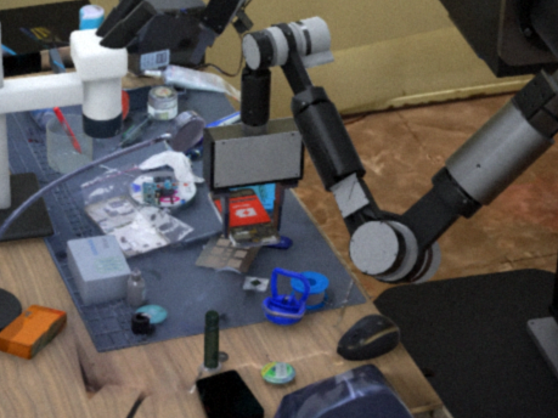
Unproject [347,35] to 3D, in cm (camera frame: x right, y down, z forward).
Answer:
(16.0, -40.7, 483.0)

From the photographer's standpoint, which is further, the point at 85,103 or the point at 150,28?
the point at 150,28

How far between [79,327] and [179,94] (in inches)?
26.84

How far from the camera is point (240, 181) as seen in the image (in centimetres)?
298.4

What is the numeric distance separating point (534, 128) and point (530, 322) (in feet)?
3.152

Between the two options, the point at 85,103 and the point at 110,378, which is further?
the point at 85,103

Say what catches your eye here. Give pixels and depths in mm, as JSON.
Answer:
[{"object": "black computer mouse", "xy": [360, 346], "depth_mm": 2894}, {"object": "phone", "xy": [242, 208], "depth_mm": 3107}, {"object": "white tissue", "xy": [184, 171], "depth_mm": 3262}]

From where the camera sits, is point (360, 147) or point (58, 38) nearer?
point (58, 38)

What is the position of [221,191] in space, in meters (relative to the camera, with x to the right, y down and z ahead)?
(-0.083, -0.026, 2.988)

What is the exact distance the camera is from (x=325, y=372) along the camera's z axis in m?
2.878

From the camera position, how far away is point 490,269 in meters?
4.408

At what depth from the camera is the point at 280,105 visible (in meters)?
4.870

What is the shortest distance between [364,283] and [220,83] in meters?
0.917

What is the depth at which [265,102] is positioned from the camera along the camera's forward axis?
293.0 centimetres

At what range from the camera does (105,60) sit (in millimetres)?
3053

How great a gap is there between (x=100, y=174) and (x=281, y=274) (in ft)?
1.562

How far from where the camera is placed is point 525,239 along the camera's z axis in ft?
14.796

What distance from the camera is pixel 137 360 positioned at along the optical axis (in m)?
2.887
